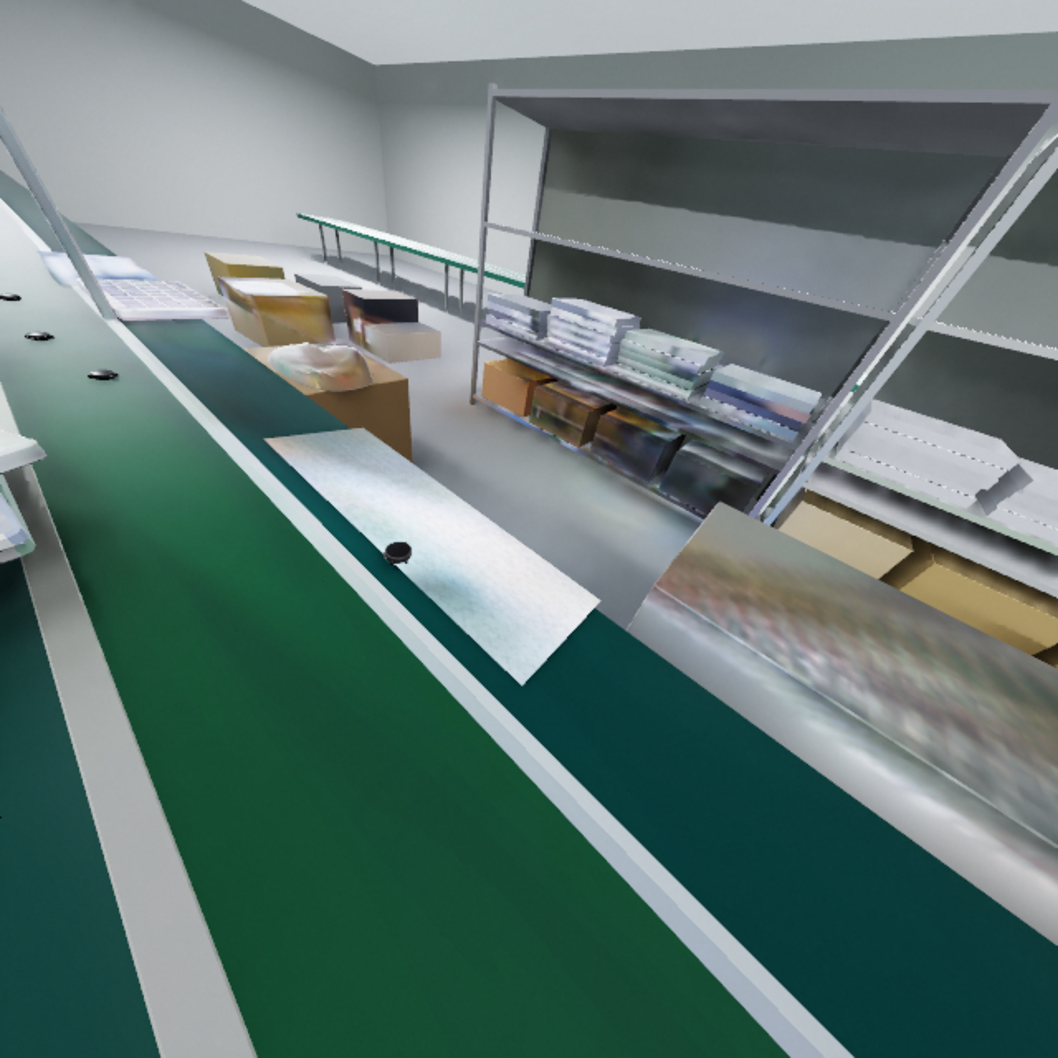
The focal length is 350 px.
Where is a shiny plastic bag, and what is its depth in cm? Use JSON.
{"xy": [336, 362], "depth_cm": 144.4}
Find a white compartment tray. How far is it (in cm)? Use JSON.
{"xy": [152, 296], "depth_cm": 134.4}
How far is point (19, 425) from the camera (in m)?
0.711
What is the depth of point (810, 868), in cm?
37.6
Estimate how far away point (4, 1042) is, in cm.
23.4
